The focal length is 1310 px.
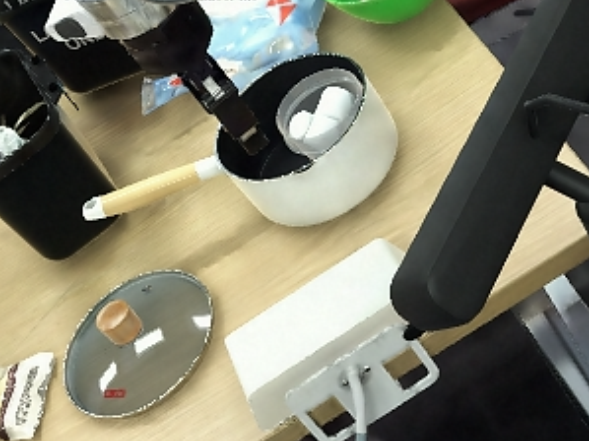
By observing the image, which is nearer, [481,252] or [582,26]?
[481,252]

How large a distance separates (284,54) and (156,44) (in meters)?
0.296

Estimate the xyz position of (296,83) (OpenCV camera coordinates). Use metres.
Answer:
(0.002, -0.140, 1.338)

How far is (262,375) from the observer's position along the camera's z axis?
3.631 ft

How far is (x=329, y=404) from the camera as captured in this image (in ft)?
3.738

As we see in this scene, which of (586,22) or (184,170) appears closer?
(586,22)

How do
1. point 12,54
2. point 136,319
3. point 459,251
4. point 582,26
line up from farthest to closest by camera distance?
point 12,54 > point 136,319 > point 582,26 > point 459,251

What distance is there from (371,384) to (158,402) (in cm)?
20.9

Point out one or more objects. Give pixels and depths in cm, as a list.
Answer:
- glass pot lid [134, 353]: 124.3 cm
- white power socket box [335, 323]: 110.3 cm

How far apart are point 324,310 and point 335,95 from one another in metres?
0.243

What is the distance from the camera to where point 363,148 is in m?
1.227

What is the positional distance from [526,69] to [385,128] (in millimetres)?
707

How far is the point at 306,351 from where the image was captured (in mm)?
1099

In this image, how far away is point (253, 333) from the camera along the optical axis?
1.143 meters

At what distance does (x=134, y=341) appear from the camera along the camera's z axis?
1.250 metres

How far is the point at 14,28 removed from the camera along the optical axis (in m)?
1.502

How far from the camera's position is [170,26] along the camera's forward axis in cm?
109.4

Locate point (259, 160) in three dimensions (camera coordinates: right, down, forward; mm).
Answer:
(-37, -62, 1354)
